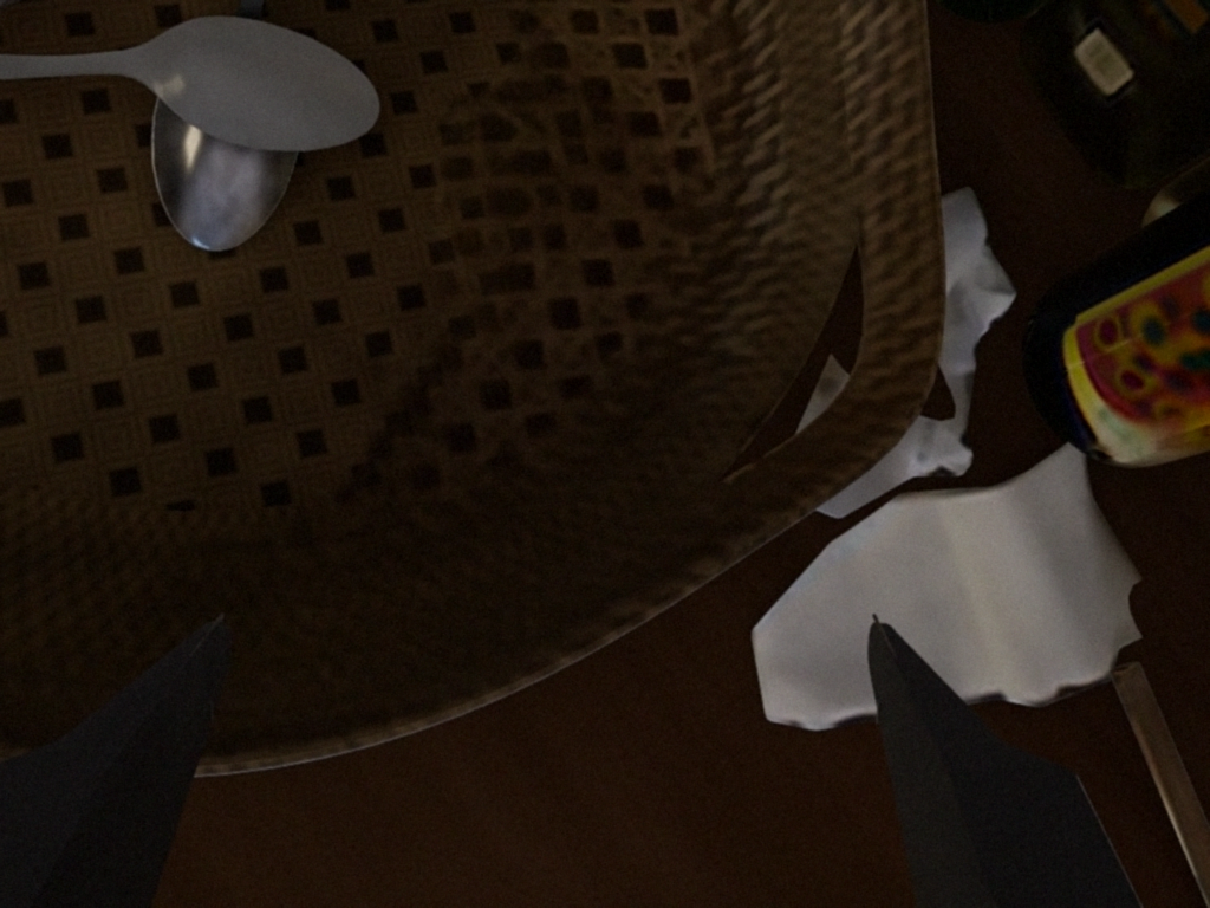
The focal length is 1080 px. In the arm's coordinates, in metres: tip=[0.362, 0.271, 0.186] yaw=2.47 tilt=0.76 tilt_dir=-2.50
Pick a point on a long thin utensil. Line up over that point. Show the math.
Long thin utensil: pixel (1197, 823)
Where the gripper would land: (446, 647)
Gap right in the image ≈ 0.260 m
Gap up in the image ≈ -0.055 m
Image right, in the arm's axes = (cos(yaw), sin(yaw)) = (cos(2.47), sin(2.47)) = (-0.783, 0.622)
Image up, in the arm's axes = (-sin(yaw), cos(yaw)) = (-0.622, -0.783)
Move = gap right · image right + gap up · image up = 0.260 · (-0.783, 0.622) + (-0.055) · (-0.622, -0.783) = (-0.169, 0.205) m
Target = tip + move = (0.362, 0.271) + (-0.169, 0.205) = (0.193, 0.476) m
Distance to move = √((-0.169)² + 0.205²) = 0.266 m
Already lined up (within 0.02 m)? 0.266 ≥ 0.02, so no
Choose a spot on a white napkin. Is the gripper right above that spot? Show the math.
White napkin: pixel (949, 575)
Where the gripper would land: (446, 647)
Gap right in the image ≈ 0.178 m
Gap up in the image ≈ 0.028 m
Image right, in the arm's axes = (cos(yaw), sin(yaw)) = (cos(2.47), sin(2.47)) = (-0.783, 0.622)
Image up, in the arm's axes = (-sin(yaw), cos(yaw)) = (-0.622, -0.783)
Move = gap right · image right + gap up · image up = 0.178 · (-0.783, 0.622) + 0.028 · (-0.622, -0.783) = (-0.157, 0.089) m
Target = tip + move = (0.362, 0.271) + (-0.157, 0.089) = (0.205, 0.360) m
Distance to move = √((-0.157)² + 0.089²) = 0.180 m
Lined up (within 0.02 m)? 0.180 ≥ 0.02, so no
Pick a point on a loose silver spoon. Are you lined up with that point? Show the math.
Loose silver spoon: pixel (233, 79)
Where the gripper would land: (446, 647)
Gap right in the image ≈ -0.066 m
Gap up in the image ≈ 0.167 m
Image right, in the arm's axes = (cos(yaw), sin(yaw)) = (cos(2.47), sin(2.47)) = (-0.783, 0.622)
Image up, in the arm's axes = (-sin(yaw), cos(yaw)) = (-0.622, -0.783)
Move = gap right · image right + gap up · image up = -0.066 · (-0.783, 0.622) + 0.167 · (-0.622, -0.783) = (-0.052, -0.172) m
Target = tip + move = (0.362, 0.271) + (-0.052, -0.172) = (0.310, 0.099) m
Distance to move = √((-0.052)² + (-0.172)²) = 0.180 m
Lined up (within 0.02 m)? 0.180 ≥ 0.02, so no
